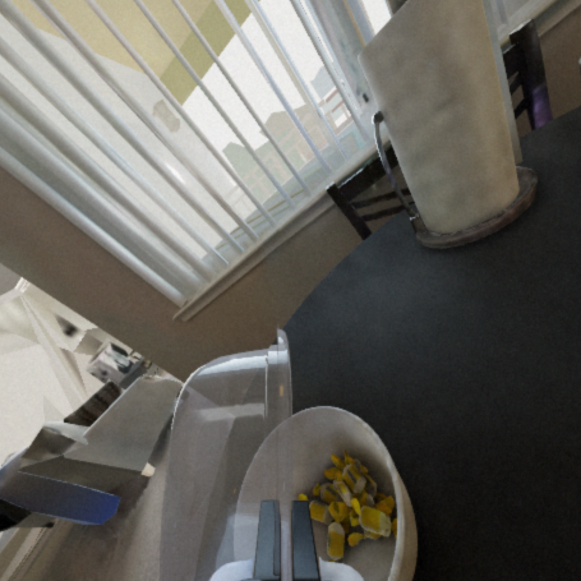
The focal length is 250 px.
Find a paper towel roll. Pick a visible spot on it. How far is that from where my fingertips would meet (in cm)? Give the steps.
Where the fingertips would meet: pixel (285, 526), depth: about 9.5 cm
Paper towel roll: pixel (452, 110), depth: about 29.8 cm
Forward = object depth - fingertip depth = 29.8 - 9.5 = 20.3 cm
Right of the fingertips: about 20.4 cm
Down from the fingertips: about -33.2 cm
Straight-line distance = sqrt(forward^2 + right^2 + down^2) = sqrt(20.3^2 + 20.4^2 + (-33.2)^2) = 43.9 cm
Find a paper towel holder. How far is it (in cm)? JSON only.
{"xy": [512, 212], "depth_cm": 34.7}
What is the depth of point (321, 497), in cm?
25.7
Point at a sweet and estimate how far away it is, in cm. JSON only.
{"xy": [351, 480], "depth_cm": 23.0}
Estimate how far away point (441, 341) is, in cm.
30.5
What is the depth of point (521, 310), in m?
0.268
